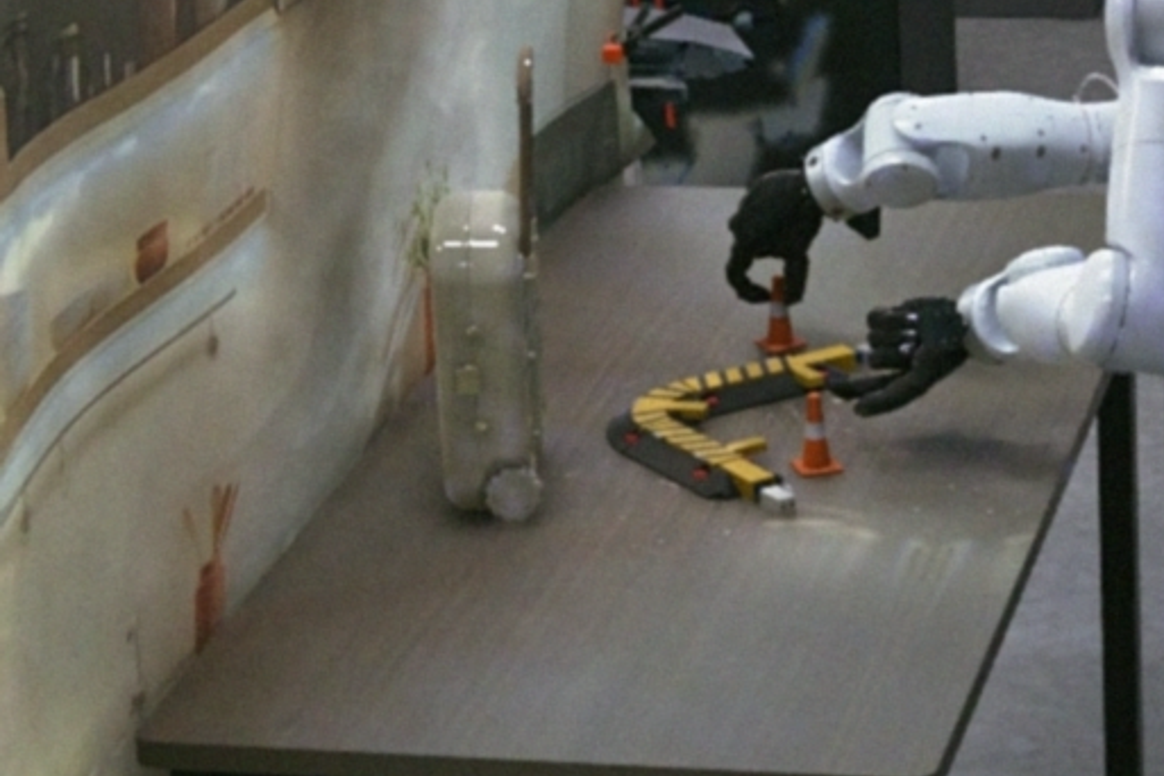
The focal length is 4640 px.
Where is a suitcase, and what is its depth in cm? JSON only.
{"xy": [486, 252], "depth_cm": 433.3}
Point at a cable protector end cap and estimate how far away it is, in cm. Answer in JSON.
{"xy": [747, 473], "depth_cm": 444.7}
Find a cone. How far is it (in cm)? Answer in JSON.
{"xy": [781, 332], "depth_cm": 481.6}
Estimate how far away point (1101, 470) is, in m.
5.319
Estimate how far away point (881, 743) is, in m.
3.890
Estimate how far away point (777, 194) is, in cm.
474.0
